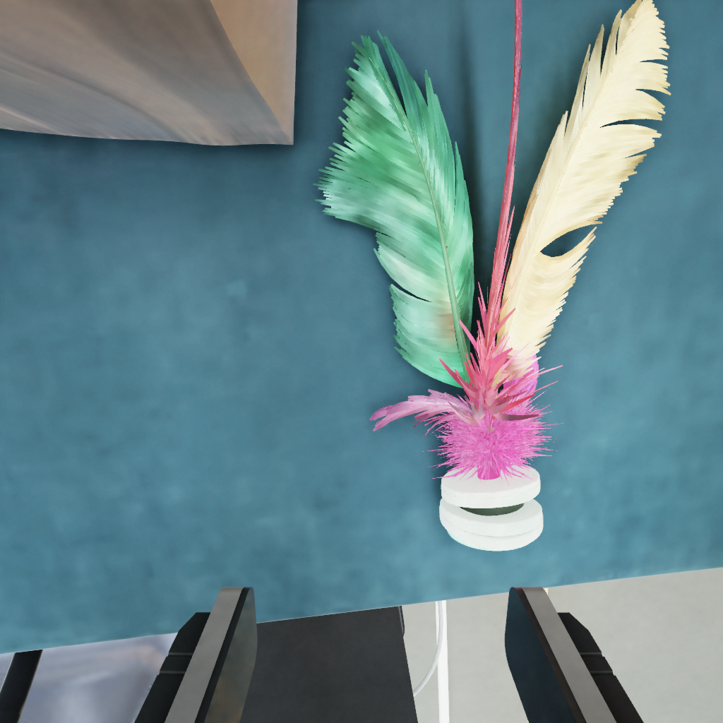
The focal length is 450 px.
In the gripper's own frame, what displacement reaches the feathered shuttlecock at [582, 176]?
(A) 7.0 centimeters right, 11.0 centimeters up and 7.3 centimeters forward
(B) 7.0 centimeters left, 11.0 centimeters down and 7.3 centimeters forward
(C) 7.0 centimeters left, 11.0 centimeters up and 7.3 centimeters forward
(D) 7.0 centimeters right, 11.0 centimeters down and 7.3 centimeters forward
A
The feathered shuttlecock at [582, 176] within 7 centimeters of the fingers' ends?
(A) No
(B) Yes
A
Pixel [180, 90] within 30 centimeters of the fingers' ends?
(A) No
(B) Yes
B
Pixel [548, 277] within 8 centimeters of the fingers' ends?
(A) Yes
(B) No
B
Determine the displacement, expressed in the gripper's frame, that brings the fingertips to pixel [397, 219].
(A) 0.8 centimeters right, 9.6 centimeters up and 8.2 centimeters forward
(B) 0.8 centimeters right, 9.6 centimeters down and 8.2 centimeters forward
A
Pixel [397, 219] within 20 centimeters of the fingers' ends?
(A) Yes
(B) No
A
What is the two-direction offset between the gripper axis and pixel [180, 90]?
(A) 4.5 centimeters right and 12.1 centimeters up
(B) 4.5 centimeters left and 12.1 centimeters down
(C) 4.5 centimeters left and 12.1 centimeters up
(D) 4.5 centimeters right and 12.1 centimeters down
C
